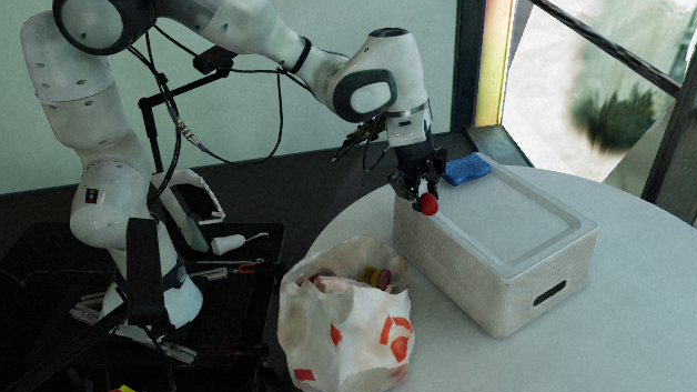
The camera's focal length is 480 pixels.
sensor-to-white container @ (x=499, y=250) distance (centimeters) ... 97.0
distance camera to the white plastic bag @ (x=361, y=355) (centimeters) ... 84.2
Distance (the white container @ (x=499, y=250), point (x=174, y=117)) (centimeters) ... 65.5
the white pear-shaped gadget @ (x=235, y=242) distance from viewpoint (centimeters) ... 122.4
